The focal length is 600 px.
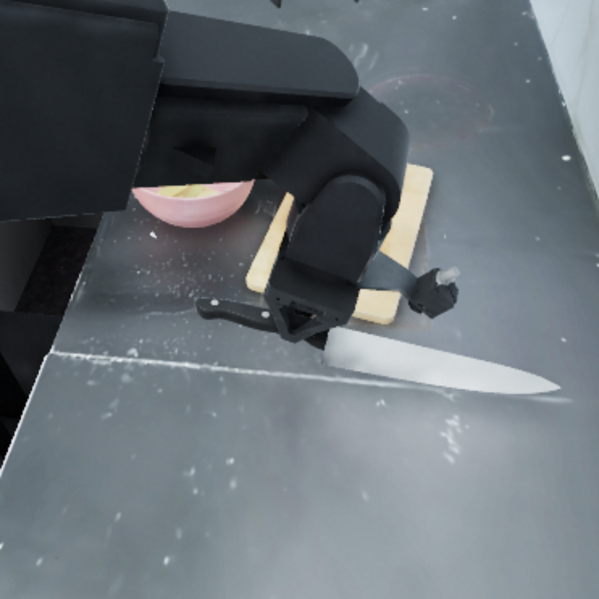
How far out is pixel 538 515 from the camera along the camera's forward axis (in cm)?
49.0

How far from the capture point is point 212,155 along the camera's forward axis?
315mm

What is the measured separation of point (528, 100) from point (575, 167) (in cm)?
15.4

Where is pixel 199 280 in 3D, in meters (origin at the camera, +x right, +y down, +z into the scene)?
(-0.108, -0.019, 0.645)

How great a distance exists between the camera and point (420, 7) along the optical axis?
42.99 inches

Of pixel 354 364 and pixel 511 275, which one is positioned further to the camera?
pixel 511 275

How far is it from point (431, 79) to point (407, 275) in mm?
570

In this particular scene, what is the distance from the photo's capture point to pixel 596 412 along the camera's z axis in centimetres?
56.1

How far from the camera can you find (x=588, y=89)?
32.92 inches

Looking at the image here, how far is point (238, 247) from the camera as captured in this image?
26.79 inches

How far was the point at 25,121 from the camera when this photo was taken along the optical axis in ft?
0.738

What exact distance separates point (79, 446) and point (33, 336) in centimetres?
94.3

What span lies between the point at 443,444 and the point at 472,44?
0.736 metres

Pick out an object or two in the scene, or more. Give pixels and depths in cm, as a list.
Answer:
- steel kitchen knife (388,357): 51.7 cm

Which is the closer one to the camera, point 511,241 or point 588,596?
point 588,596

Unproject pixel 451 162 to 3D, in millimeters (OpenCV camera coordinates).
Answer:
(196, -174, 806)

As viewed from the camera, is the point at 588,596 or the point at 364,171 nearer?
the point at 364,171

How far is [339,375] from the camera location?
573 mm
